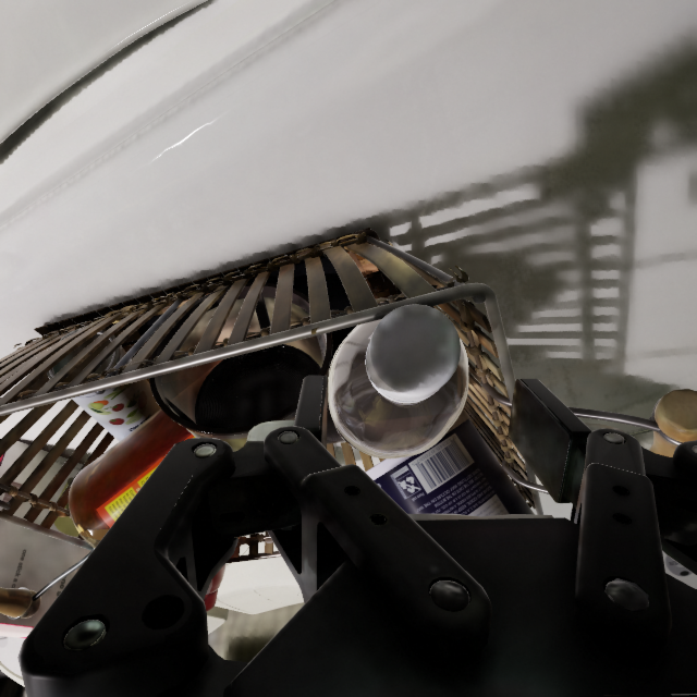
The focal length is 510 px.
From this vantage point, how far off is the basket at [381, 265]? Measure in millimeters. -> 215mm
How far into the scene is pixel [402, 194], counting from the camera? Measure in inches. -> 10.1in
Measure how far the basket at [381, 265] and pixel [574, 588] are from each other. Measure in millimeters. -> 155mm
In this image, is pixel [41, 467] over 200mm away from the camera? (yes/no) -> yes
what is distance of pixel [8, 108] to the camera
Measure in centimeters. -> 24.5cm
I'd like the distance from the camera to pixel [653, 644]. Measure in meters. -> 0.067m
